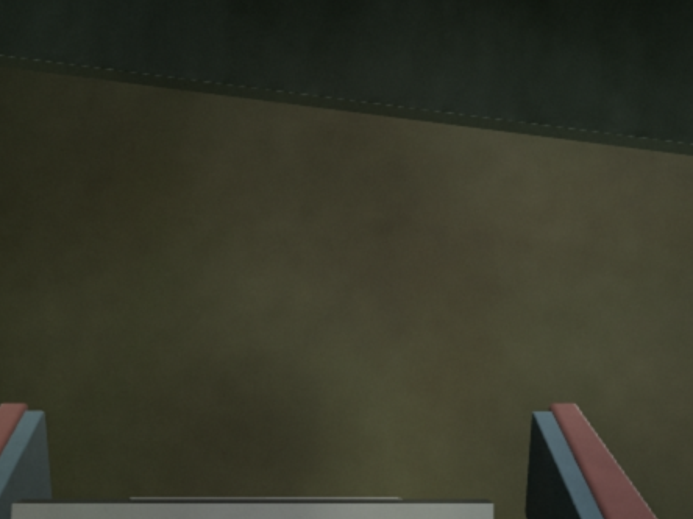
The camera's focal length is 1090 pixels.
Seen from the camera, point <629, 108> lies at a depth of 979 mm.
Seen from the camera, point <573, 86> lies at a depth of 983 mm.
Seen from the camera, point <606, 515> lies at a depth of 146 mm.
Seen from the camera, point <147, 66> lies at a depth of 982 mm.
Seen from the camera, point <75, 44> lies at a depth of 986 mm.
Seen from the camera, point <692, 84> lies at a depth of 985 mm.
